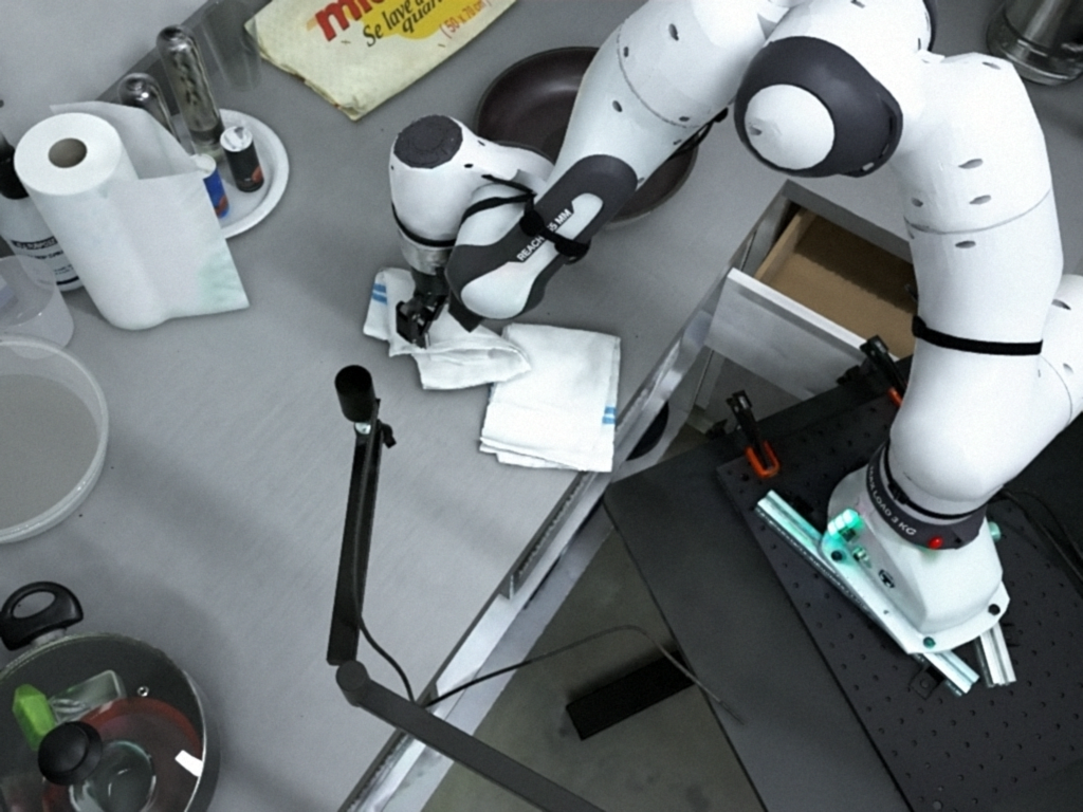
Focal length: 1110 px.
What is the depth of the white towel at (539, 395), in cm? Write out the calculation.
Actual size ≈ 16.0 cm
Opposite edges: (489, 392), (616, 402)
Apparent size = √((616 - 489)² + (402 - 392)²) = 127 px
Distance = focal length × actual size / apparent size = 1110 × 16.0 / 127 = 139.8 cm
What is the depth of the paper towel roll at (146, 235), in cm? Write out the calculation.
Actual size ≈ 29.9 cm
Opposite edges: (66, 103), (194, 315)
Apparent size = √((194 - 66)² + (315 - 103)²) = 248 px
Distance = focal length × actual size / apparent size = 1110 × 29.9 / 248 = 133.8 cm
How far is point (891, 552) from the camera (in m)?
1.164
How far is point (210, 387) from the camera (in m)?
1.396
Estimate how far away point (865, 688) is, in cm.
120.7
